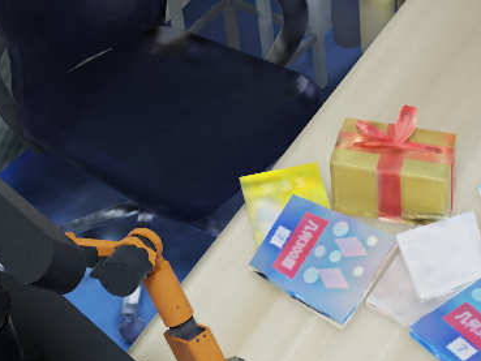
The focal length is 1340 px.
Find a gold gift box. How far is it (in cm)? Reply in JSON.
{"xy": [386, 177], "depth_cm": 221.7}
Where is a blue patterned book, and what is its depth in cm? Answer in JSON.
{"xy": [312, 262], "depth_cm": 221.1}
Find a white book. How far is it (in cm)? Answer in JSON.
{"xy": [433, 249], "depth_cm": 220.6}
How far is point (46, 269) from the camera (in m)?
1.016
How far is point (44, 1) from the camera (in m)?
2.941
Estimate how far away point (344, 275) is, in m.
2.187
